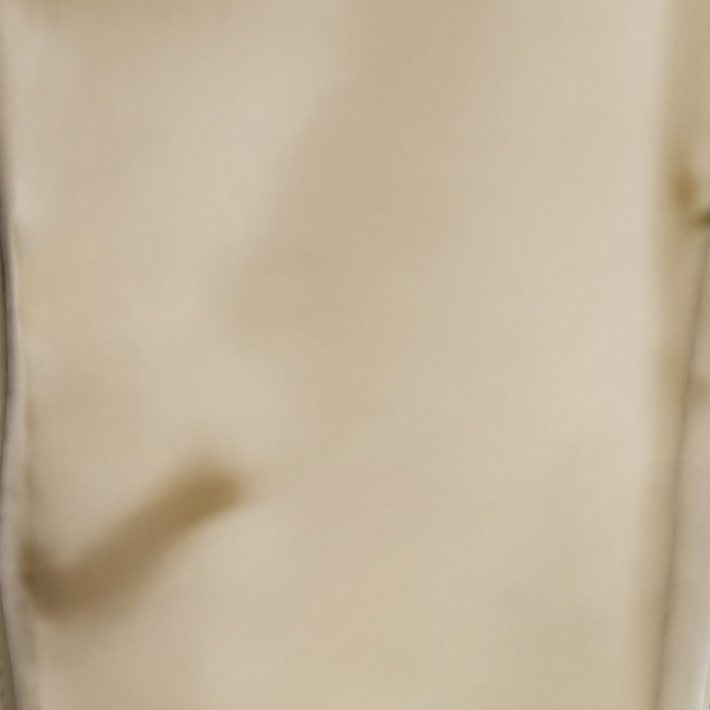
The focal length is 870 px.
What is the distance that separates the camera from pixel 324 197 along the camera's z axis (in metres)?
0.079

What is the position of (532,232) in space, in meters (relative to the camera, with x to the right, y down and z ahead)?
(0.018, -0.013, 0.090)

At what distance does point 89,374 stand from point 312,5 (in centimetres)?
3.7

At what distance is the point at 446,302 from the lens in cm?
8.8

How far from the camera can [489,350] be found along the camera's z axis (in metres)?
0.092

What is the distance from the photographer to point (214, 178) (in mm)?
74

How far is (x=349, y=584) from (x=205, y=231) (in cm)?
4.3

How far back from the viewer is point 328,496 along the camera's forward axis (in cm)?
9.2

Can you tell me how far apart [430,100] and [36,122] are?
3.5cm

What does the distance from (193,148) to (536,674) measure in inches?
2.83

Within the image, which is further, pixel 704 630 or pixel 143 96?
pixel 704 630

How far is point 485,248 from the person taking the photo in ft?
0.288

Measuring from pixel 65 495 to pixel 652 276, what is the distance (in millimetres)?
66

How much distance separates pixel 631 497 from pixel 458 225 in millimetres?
41

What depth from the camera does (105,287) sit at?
7.4cm

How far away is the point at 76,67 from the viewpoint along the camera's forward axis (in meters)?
0.069

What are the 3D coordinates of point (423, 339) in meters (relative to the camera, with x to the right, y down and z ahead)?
(0.007, -0.002, 0.089)

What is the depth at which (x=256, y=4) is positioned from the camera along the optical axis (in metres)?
0.072

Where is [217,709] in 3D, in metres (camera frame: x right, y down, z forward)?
(-0.015, 0.039, 0.094)
